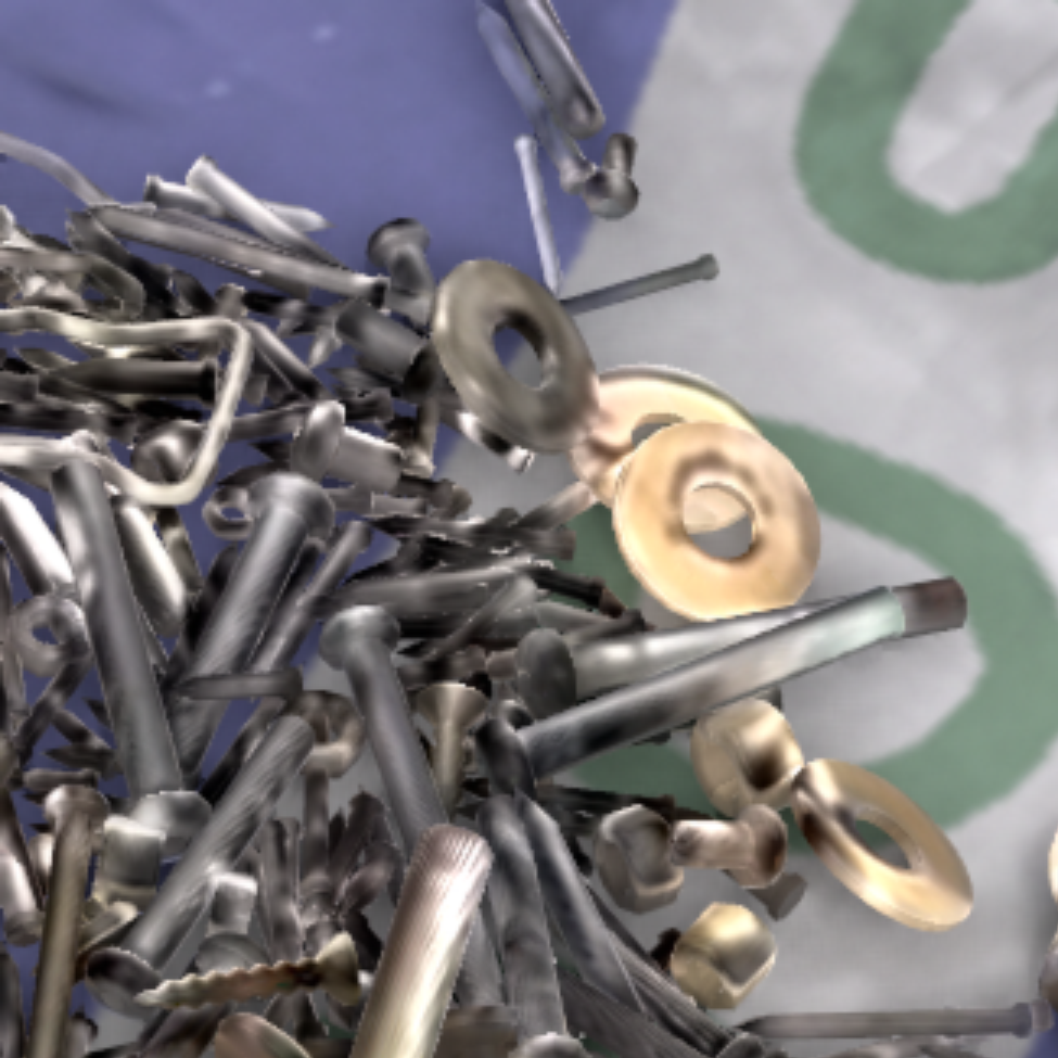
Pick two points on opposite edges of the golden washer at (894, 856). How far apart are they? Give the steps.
Actual size ≈ 1.6 cm
Endpoints: (804, 766), (960, 922)
Size in pixels = √((960 − 804)² + (922 − 766)²) = 221 px
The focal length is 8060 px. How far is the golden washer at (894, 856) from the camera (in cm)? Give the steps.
Depth = focal length × actual size / size in pixels = 8060 × 1.6 / 221 = 58.4 cm
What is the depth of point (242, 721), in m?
0.596
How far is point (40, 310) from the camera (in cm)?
61.1
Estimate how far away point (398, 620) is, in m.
0.602
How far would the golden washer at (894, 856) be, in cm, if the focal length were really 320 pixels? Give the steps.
Depth = focal length × actual size / size in pixels = 320 × 1.6 / 221 = 2.3 cm
